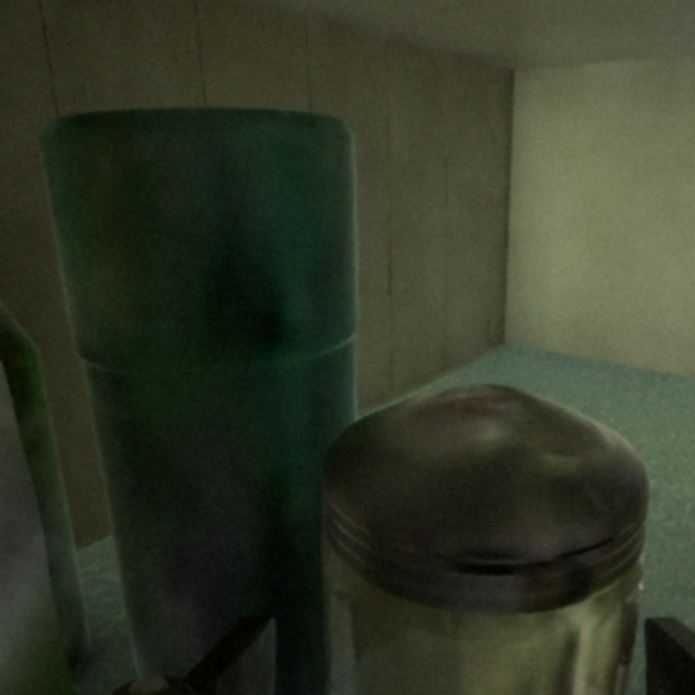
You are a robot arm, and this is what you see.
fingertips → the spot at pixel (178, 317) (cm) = 10.5
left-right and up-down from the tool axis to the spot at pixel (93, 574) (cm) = left: 17.1, then down: 2.2
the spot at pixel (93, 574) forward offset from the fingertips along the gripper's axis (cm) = 16.4
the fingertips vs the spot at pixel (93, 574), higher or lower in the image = lower
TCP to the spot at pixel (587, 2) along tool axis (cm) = 17.8
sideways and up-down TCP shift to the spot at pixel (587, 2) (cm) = right: 8.0, then up: 28.6
